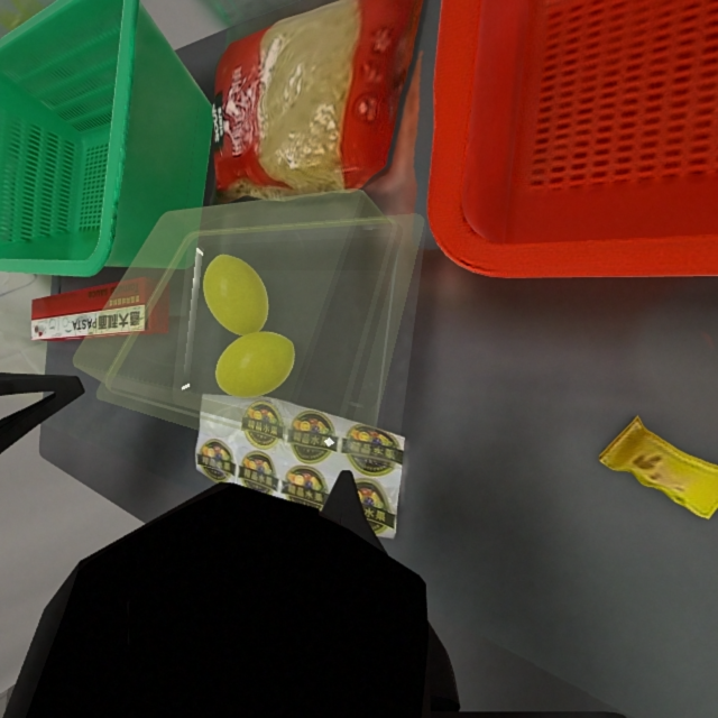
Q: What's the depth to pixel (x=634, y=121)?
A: 180 millimetres
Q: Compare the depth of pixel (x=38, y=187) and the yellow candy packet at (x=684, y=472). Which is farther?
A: pixel (x=38, y=187)
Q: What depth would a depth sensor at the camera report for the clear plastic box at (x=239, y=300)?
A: 157 millimetres
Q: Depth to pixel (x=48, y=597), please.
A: 550 millimetres
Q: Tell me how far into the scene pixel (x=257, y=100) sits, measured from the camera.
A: 267 millimetres
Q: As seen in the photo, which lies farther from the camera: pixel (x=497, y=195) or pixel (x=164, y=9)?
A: pixel (x=164, y=9)
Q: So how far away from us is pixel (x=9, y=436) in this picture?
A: 195 millimetres
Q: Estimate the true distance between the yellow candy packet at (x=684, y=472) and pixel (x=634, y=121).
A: 213 millimetres
